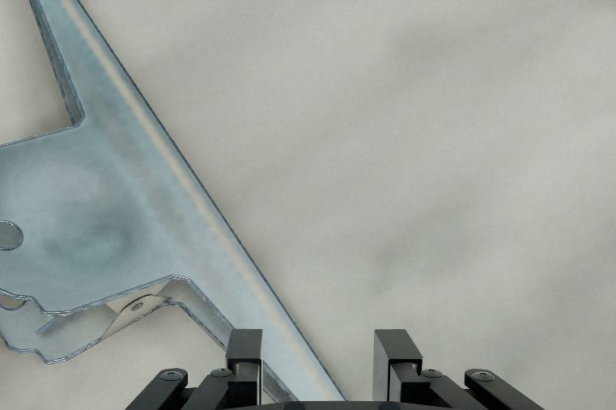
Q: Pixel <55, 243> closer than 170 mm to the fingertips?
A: Yes
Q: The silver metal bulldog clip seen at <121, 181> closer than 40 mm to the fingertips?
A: No
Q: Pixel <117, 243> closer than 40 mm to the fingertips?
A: No
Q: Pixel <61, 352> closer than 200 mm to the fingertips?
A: Yes
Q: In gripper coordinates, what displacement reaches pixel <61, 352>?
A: Left 73 mm, then down 14 mm, then forward 49 mm
